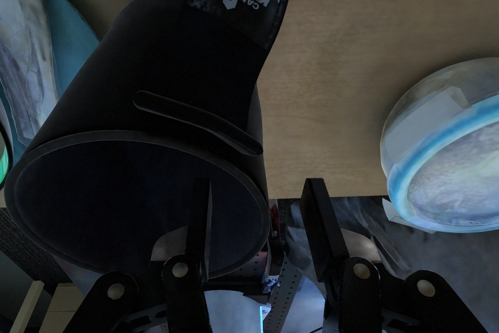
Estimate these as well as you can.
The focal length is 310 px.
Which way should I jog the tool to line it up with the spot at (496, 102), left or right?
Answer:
right
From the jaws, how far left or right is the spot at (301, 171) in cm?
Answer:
right: 7cm
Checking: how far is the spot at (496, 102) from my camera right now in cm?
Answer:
20cm
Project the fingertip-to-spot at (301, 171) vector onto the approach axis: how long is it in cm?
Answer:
16cm
